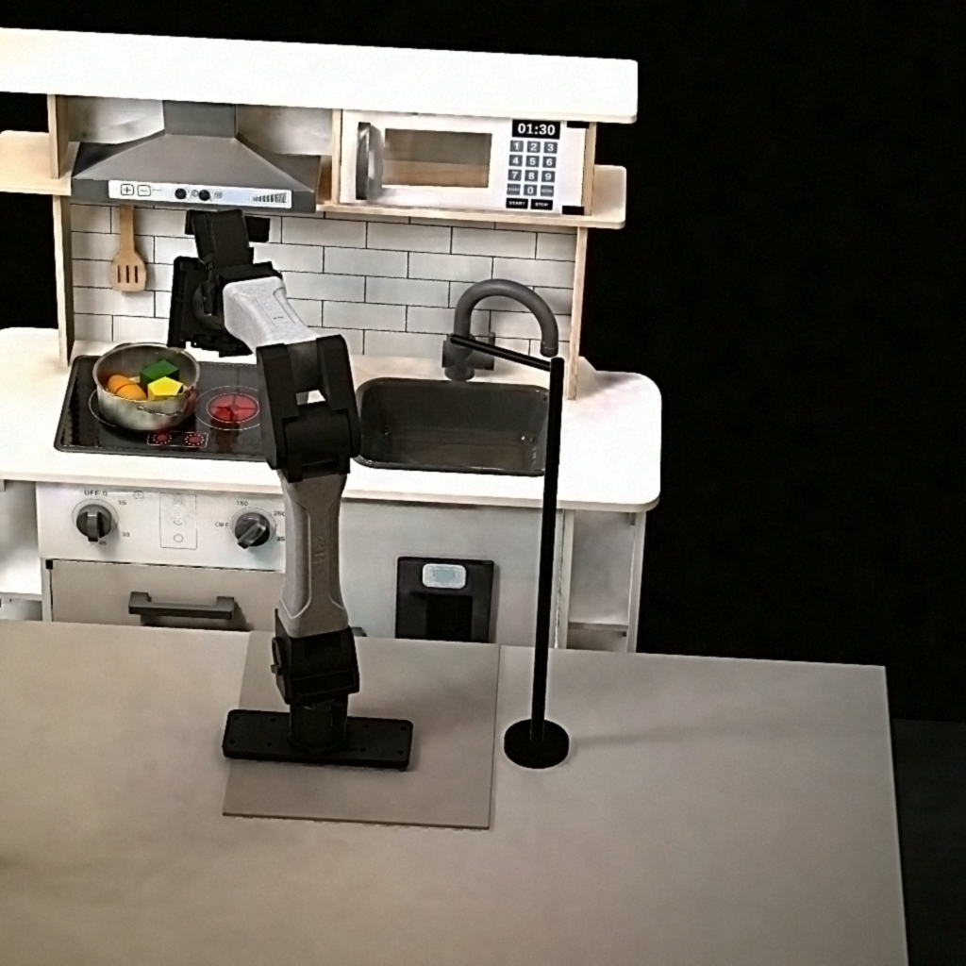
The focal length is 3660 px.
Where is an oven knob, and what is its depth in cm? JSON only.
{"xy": [258, 532], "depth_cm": 412.9}
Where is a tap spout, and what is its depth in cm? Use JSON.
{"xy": [507, 287], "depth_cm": 420.1}
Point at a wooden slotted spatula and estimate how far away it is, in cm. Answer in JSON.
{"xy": [127, 247], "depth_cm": 422.9}
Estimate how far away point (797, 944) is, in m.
3.701
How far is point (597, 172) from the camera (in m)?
4.175
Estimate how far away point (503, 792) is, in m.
3.878
